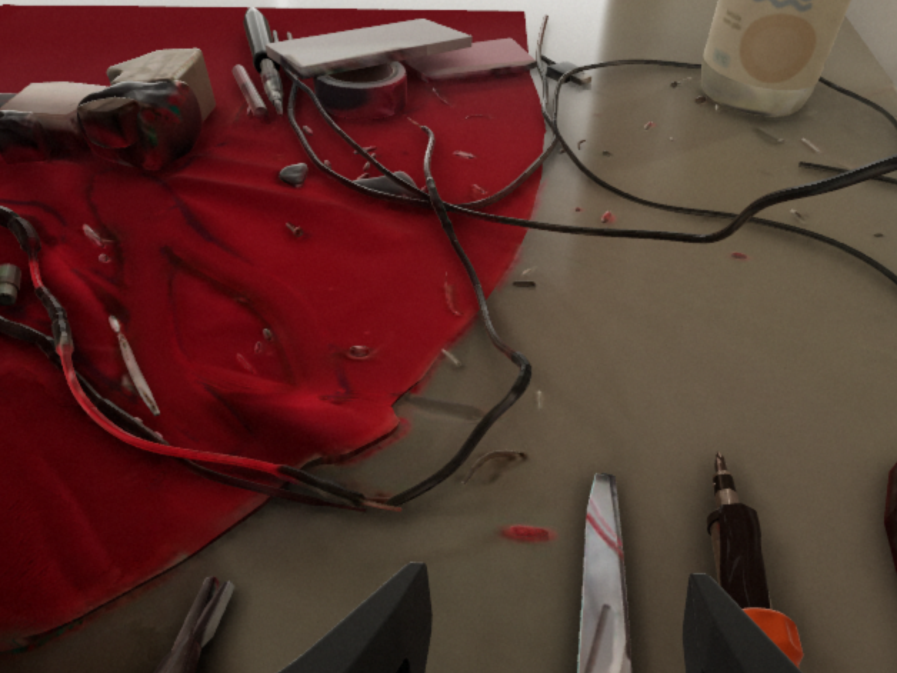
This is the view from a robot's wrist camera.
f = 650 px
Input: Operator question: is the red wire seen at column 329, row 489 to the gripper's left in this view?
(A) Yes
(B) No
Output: A
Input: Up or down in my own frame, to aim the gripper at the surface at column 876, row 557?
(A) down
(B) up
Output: A
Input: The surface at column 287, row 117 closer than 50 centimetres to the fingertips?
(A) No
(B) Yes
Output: B
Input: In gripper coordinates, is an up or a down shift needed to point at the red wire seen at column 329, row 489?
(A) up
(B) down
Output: B
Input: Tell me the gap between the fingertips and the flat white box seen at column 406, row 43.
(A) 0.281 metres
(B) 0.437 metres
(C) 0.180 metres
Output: B
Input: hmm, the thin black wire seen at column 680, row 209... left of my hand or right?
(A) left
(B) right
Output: B
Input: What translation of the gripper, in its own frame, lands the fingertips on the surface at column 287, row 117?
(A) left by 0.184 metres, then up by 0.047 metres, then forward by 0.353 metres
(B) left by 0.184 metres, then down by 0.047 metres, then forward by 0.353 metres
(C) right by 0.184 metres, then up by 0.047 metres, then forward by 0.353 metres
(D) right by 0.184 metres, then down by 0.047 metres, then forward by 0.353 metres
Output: A
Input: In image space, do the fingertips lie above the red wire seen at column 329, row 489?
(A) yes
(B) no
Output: B
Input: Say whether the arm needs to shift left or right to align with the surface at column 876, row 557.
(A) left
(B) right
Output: B
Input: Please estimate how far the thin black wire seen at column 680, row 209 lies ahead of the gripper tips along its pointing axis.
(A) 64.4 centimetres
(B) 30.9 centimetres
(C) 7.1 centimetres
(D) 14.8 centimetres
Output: B
